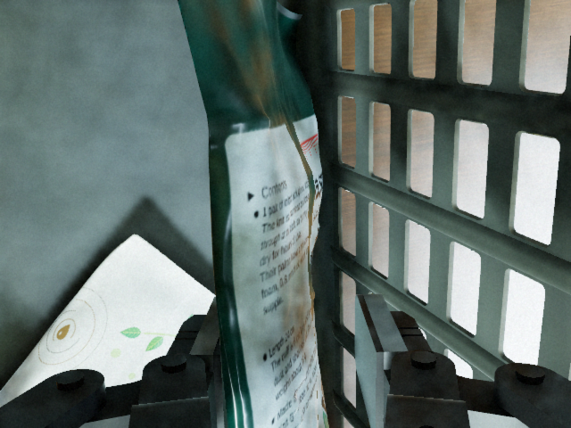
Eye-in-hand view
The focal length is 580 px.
Operator: Estimate, in the real 3D scene, the distance from the point at (x=285, y=155) to the point at (x=455, y=268). No need to be exact.
Robot: 0.21 meters
Operator: Measure the point at (x=90, y=272) to the point at (x=359, y=96), straight line. No need to be exact.
Robot: 0.12 meters
Operator: Measure how far the point at (x=323, y=293) and the point at (x=190, y=133) are from each other. No need to be exact.
Robot: 0.09 meters
Operator: Please verify whether the lens is less than 0.14 meters from the point at (x=359, y=96).
Robot: no
Operator: Say the depth of the point at (x=190, y=133). No need to be exact.
Robot: 0.23 meters
Operator: depth from camera for the point at (x=285, y=155)
No need to be exact.
Robot: 0.14 meters
Operator: The point at (x=323, y=293) and the point at (x=455, y=268): which one is nearer to the camera?
Robot: the point at (x=323, y=293)
Operator: Let me know the depth of the point at (x=90, y=272). No need to be exact.
Robot: 0.23 meters
